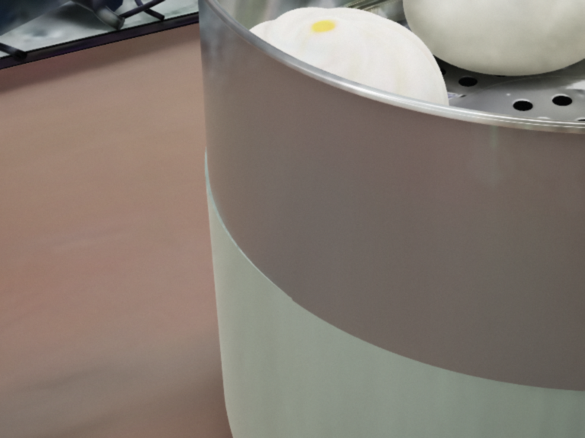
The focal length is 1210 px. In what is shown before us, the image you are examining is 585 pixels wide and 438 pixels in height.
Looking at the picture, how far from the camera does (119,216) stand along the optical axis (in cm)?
61.7

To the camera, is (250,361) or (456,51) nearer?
(250,361)

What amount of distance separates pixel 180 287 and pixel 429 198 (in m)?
0.289

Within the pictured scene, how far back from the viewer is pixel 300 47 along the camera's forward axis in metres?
0.380

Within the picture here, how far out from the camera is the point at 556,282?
0.964 feet

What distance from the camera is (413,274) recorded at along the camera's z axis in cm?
30.9

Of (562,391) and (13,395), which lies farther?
(13,395)

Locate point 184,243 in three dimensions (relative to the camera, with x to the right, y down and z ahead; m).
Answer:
(-0.053, 0.012, 0.595)

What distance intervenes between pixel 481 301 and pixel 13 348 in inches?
11.60

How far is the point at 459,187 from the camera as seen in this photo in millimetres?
288

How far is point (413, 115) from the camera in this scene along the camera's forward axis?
284 millimetres

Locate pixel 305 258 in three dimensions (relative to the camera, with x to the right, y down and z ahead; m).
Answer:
(0.003, 0.011, 0.333)

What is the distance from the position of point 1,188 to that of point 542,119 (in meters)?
0.430

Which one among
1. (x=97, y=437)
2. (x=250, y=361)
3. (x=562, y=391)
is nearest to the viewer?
(x=562, y=391)

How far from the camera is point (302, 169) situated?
31.7cm

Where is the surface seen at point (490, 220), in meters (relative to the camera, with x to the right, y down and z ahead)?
(0.047, 0.000, 0.290)

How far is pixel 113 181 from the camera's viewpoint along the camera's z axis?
0.643 meters

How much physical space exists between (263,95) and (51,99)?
0.421 m

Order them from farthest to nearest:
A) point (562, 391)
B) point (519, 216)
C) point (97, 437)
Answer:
point (97, 437) → point (562, 391) → point (519, 216)

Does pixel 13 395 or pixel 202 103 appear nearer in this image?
pixel 13 395

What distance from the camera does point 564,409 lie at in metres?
0.317

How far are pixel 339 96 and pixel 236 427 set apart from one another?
0.575 ft

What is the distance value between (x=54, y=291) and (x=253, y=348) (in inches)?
8.37
